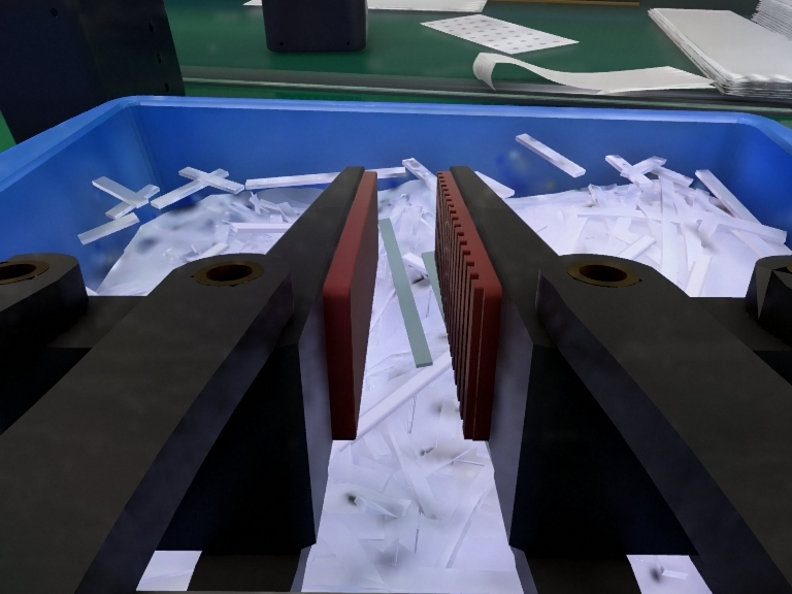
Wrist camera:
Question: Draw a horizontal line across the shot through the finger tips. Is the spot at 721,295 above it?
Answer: no

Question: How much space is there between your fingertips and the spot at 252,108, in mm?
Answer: 100

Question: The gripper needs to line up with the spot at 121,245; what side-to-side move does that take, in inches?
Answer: 4.0 to the left

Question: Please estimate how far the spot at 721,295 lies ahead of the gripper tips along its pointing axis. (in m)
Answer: 0.013

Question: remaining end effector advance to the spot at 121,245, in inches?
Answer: 2.2

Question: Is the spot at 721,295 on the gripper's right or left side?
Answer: right

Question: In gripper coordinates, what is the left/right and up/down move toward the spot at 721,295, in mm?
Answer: 87 to the right; 25 down

